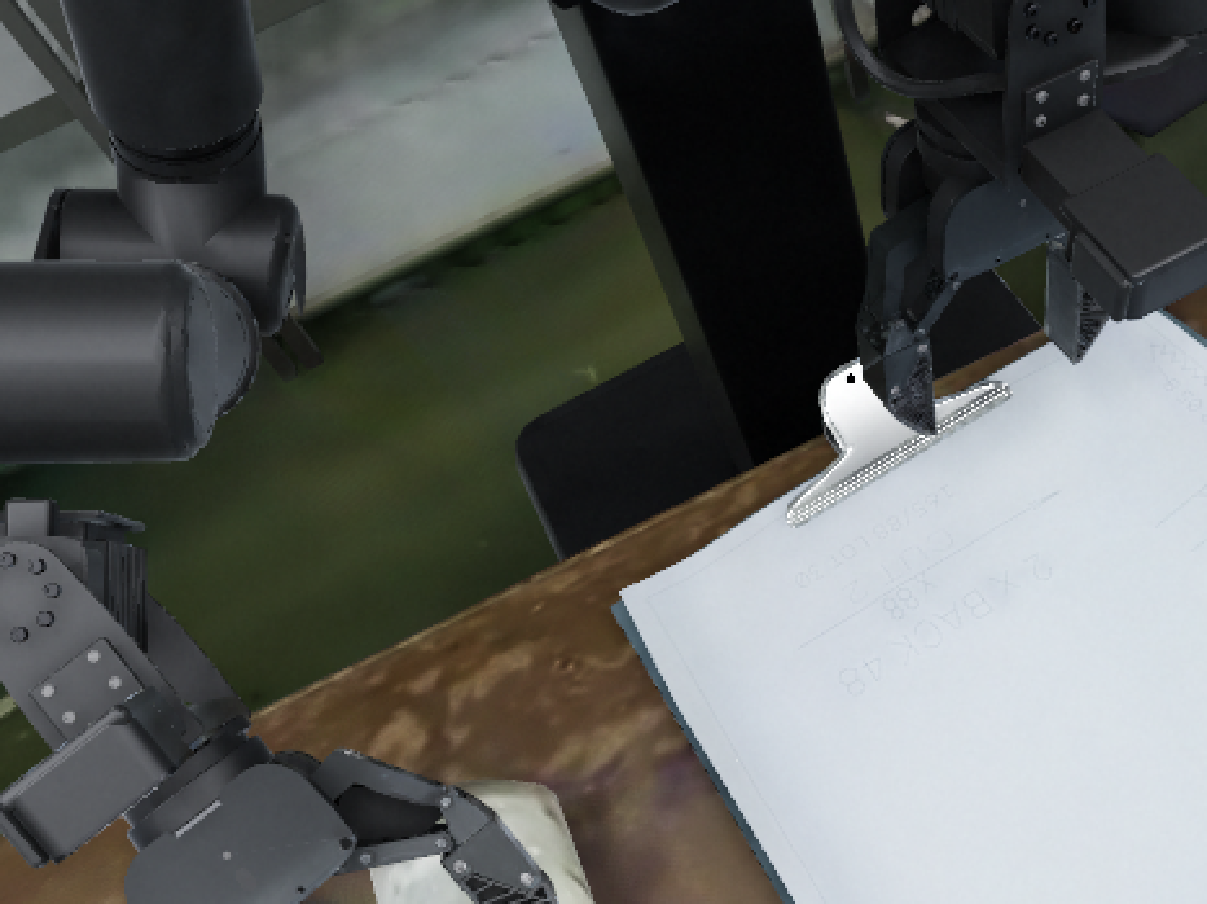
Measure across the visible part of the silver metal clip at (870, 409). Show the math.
True size ≈ 6.4 cm
Endpoints: (844, 365), (903, 463)
Apparent size = √((903 − 844)² + (463 − 365)²) = 114 px
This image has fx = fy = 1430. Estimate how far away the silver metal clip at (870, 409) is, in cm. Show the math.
Depth = focal length × true size ÷ apparent size = 1430 × 6.4 ÷ 114 = 80.3 cm
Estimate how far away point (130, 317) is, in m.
0.50
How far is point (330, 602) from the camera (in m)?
1.89
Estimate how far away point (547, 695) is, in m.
0.79
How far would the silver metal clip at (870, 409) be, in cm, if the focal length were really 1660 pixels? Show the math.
Depth = focal length × true size ÷ apparent size = 1660 × 6.4 ÷ 114 = 93.2 cm
